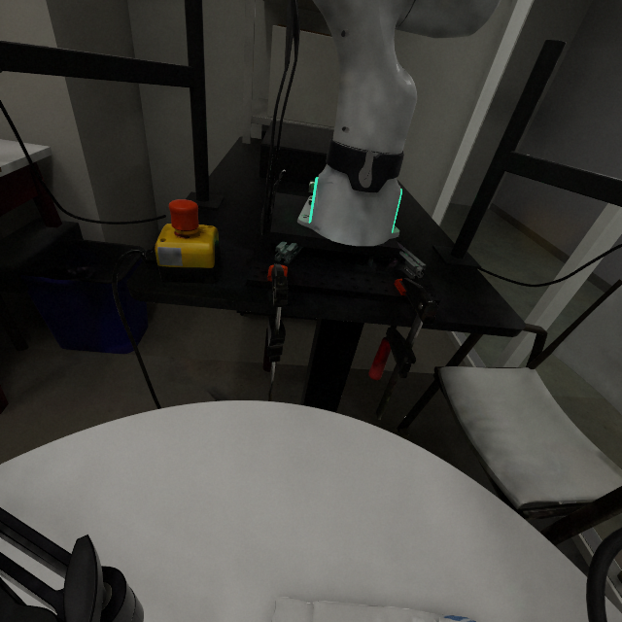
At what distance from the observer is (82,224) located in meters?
1.452

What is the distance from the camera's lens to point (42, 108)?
1187mm

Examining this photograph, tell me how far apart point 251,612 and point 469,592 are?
231 millimetres

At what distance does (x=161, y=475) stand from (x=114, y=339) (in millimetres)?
1161

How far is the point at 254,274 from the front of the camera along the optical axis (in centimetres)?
49.2

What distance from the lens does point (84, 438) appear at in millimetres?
415

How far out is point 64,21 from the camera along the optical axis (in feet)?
3.658

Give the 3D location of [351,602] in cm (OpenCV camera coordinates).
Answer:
(4.0, 29.2, 32.8)

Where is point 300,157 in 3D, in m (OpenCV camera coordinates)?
(-0.028, -0.425, 0.910)

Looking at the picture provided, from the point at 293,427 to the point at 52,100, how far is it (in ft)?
4.821

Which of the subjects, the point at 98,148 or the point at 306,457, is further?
the point at 98,148

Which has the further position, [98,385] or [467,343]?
[98,385]

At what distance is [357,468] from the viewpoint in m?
0.440

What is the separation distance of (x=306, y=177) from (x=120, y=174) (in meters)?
1.177

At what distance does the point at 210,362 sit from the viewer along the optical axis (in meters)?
1.460

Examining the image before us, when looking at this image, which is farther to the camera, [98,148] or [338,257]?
[98,148]

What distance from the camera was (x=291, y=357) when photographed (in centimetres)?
156.9
